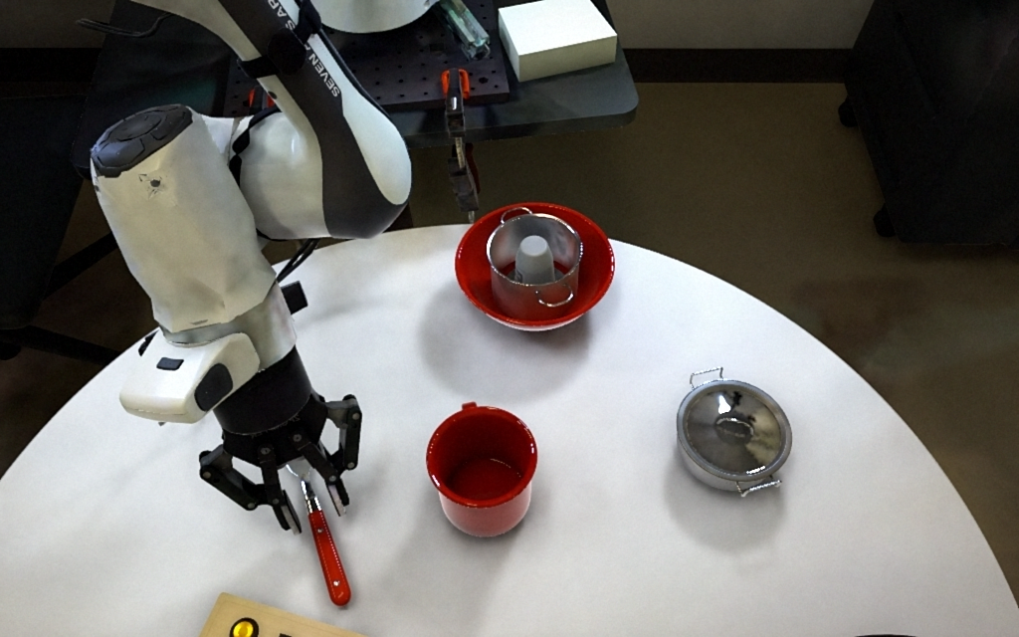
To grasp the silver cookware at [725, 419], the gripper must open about 4.0 inches.
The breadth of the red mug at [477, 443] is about 3.4 inches.
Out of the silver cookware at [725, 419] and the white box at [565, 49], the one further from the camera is the white box.
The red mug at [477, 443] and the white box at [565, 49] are 17.3 inches apart.
